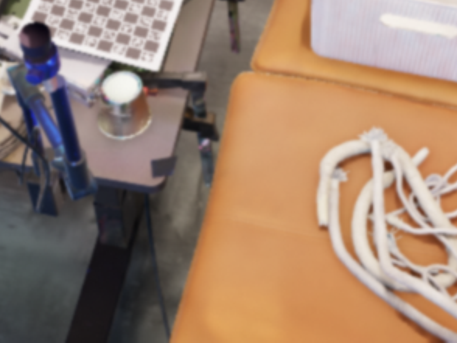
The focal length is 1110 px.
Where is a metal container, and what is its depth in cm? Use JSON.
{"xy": [125, 107], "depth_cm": 144.3}
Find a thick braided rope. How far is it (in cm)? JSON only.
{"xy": [380, 165], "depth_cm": 139.0}
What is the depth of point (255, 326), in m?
1.29
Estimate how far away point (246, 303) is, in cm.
132.1
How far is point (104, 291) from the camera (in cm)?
204.3
